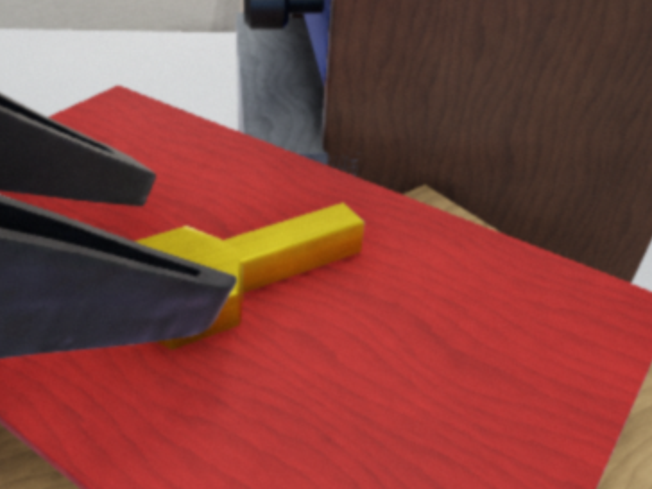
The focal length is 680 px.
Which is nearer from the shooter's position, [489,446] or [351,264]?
[489,446]

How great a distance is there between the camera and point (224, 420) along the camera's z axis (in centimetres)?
13.6

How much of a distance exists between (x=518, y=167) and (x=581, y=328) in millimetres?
126

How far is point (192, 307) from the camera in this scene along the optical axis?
0.396 feet

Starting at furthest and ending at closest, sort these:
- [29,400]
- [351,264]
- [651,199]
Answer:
[651,199] > [351,264] > [29,400]

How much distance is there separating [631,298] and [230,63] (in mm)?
439

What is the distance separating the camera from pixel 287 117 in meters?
0.284

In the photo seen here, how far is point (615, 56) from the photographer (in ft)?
0.837

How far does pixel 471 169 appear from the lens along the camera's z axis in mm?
277

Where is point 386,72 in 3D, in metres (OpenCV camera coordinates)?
(0.021, -0.061, 0.247)

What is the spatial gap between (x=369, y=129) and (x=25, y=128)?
14.5 cm

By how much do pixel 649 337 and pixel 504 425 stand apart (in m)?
0.048

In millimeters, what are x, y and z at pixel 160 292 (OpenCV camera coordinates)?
(-28, 8, 113)

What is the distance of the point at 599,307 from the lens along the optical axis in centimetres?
17.2

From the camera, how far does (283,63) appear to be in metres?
0.327

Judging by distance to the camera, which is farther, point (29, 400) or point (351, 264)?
point (351, 264)

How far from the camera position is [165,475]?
0.410 feet

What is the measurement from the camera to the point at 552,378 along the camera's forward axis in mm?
152

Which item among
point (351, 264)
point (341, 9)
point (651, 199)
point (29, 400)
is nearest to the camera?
point (29, 400)

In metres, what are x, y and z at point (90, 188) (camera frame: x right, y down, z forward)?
(-0.055, -0.013, 0.156)

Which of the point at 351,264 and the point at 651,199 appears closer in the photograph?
the point at 351,264

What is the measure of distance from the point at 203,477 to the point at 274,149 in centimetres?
12.4

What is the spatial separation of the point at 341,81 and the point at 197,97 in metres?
0.281
